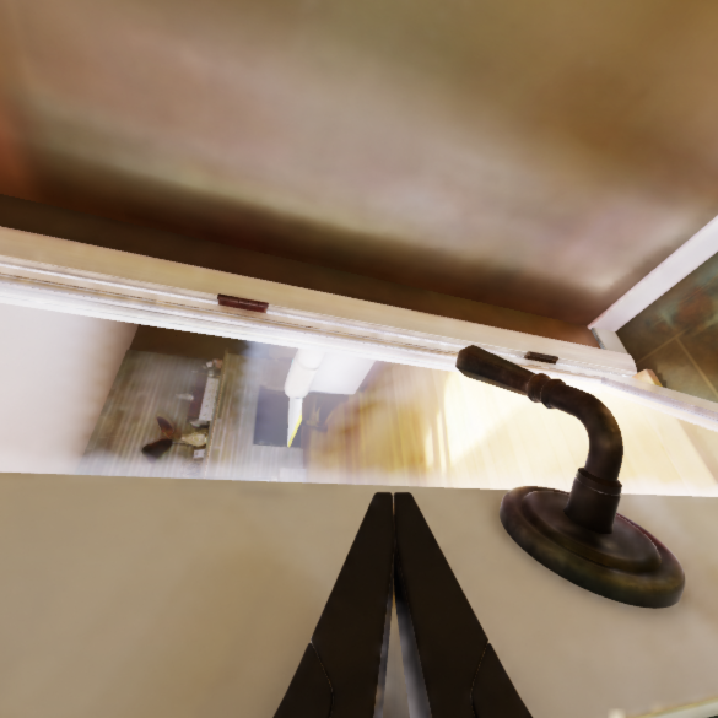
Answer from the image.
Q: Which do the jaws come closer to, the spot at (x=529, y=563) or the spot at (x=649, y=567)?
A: the spot at (x=529, y=563)
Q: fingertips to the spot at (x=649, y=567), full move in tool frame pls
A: 9.4 cm right; 6.0 cm down; 2.2 cm forward
